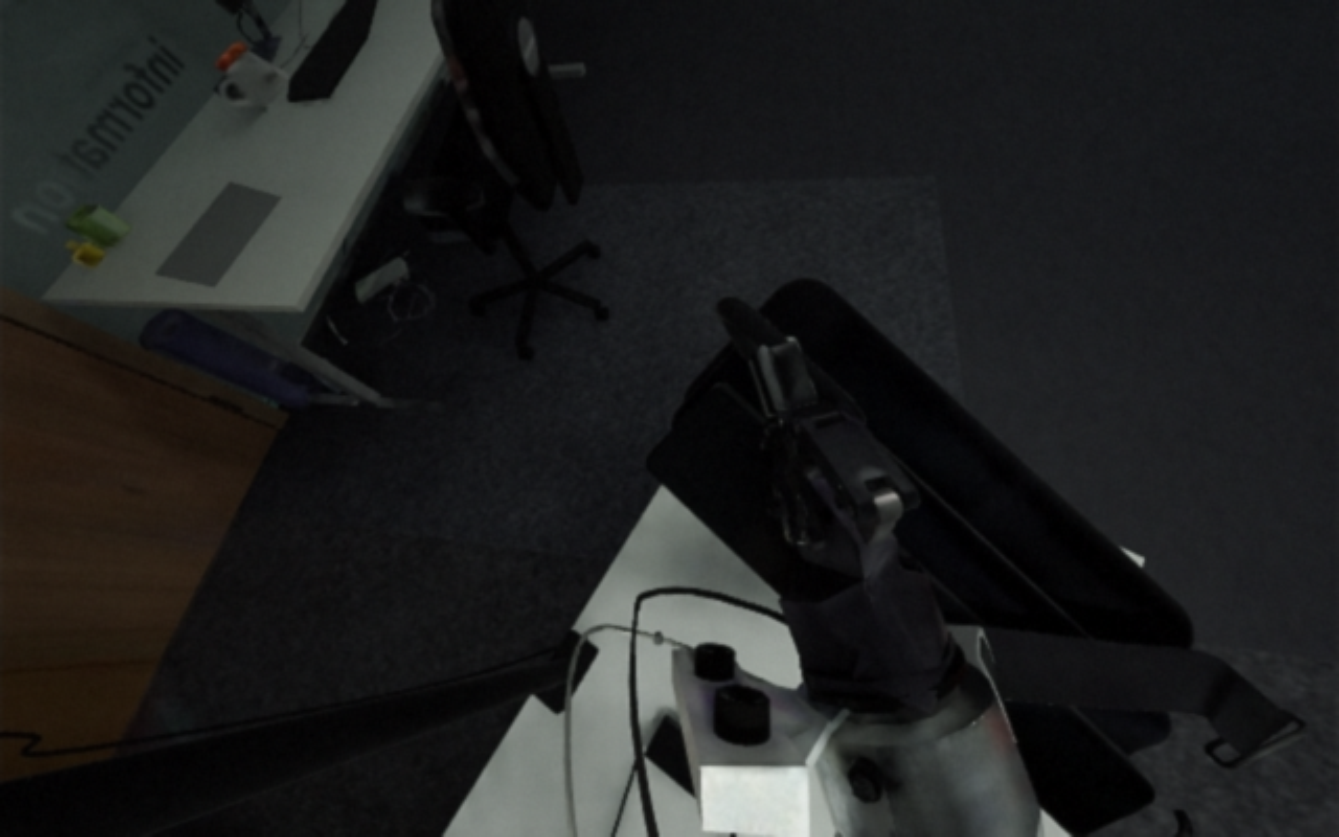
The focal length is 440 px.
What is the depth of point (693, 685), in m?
0.223
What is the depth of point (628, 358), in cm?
170.5
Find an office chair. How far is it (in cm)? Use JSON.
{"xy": [492, 147], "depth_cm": 98.4}
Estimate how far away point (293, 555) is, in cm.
157.0
